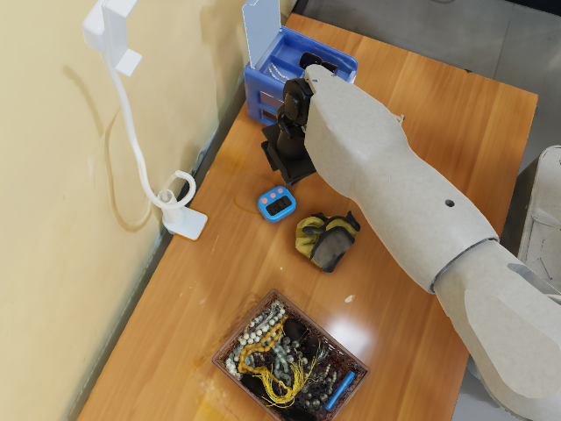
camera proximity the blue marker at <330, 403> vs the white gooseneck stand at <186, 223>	the blue marker
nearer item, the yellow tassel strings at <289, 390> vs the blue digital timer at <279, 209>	the yellow tassel strings
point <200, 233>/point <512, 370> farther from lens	point <200, 233>
